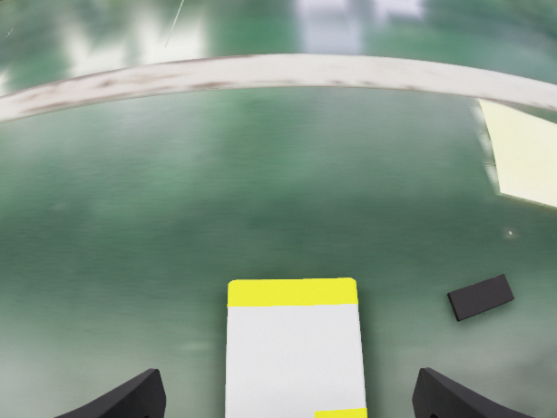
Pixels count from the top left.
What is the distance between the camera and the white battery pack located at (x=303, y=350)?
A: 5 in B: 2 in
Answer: A
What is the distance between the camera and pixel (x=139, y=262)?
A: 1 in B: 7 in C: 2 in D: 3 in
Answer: B
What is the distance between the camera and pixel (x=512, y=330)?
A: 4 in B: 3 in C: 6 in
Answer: C
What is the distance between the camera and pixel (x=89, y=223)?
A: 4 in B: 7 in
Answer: B
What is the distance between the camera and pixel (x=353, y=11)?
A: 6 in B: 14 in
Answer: B
